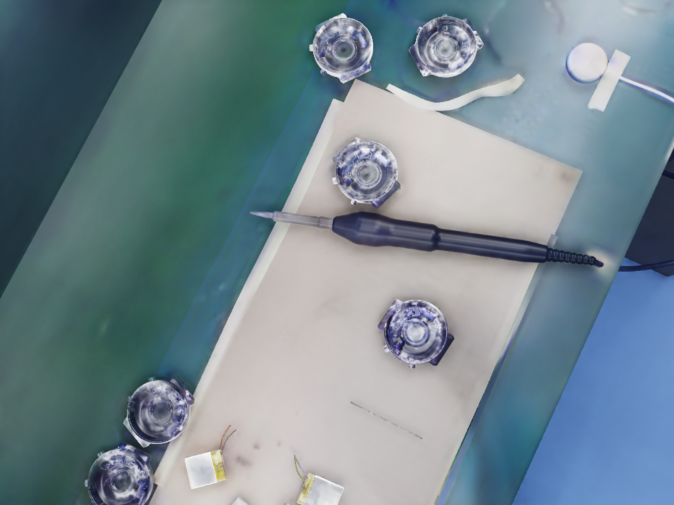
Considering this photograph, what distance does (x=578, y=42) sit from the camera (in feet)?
1.956

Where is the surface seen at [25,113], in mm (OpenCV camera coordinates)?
(-241, -108, 627)

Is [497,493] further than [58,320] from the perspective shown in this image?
No

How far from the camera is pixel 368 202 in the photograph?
1.894ft

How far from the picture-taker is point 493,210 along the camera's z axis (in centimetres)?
58.1

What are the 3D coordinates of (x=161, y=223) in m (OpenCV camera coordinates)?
(-0.130, -0.022, 0.601)

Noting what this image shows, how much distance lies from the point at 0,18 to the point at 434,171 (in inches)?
14.34

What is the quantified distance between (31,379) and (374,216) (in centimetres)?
27.8

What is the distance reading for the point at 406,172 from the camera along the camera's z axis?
590 mm

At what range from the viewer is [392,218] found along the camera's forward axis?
1.865ft

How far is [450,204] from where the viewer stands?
0.584m

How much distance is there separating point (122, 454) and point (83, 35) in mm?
322

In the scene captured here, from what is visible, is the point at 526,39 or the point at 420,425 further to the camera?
the point at 526,39

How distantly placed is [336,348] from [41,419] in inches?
8.71

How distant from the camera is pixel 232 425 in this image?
0.573m

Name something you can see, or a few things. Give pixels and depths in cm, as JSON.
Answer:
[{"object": "dark soldering iron", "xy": [362, 233], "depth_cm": 56.1}]

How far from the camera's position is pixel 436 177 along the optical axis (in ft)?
1.928
